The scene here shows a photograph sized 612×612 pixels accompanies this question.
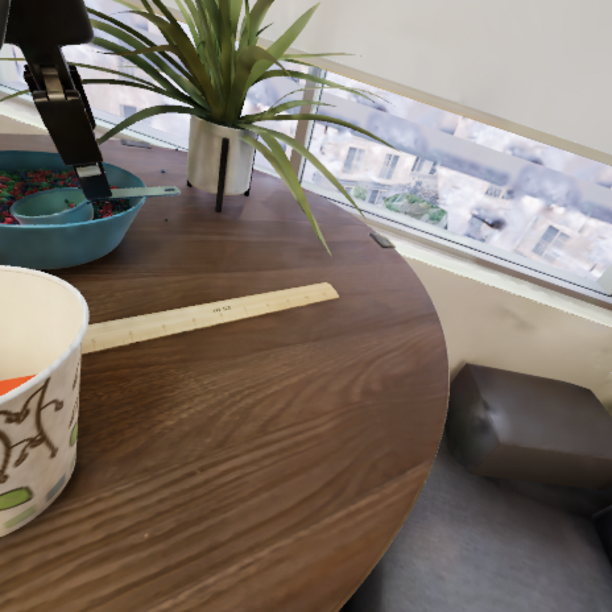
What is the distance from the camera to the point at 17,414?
13.8 centimetres

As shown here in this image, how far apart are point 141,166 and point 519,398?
1172 mm

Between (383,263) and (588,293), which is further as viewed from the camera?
(588,293)

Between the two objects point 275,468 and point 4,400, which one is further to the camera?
point 275,468

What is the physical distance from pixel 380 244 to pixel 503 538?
2.814ft

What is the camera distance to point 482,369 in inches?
41.68

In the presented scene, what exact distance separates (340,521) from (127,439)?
0.483 feet

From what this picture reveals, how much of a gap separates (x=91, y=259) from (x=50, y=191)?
0.081 metres

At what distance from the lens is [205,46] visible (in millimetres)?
388

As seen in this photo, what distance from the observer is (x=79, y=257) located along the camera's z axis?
0.329 meters

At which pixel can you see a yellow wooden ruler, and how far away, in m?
[144, 330], 0.300 m

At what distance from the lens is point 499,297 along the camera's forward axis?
3.250 feet

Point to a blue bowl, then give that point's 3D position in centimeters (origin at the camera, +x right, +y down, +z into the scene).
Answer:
(108, 231), at (-18.5, -7.6, 32.1)

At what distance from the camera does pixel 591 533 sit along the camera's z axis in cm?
92.7

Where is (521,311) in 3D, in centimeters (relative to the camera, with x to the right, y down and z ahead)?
(70.8, 1.1, 100.0)

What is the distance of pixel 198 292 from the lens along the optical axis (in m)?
0.357

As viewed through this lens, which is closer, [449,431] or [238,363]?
[238,363]

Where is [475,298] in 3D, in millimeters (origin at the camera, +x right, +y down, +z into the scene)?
(563, -33, 1016)

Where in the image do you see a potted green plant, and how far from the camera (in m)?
(215, 136), 0.437 m

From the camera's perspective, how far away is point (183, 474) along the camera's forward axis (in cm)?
22.9
